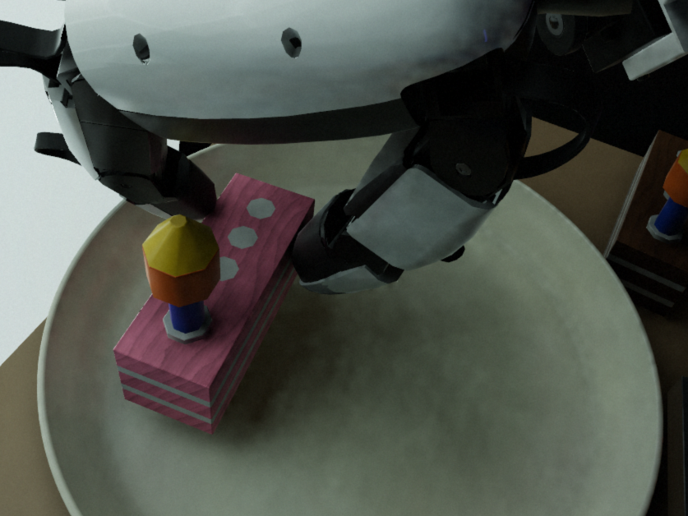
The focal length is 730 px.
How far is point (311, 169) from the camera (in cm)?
31.1
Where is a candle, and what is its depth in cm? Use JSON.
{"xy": [182, 258], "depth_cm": 17.9}
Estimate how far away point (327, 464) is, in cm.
22.9
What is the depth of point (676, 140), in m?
0.324
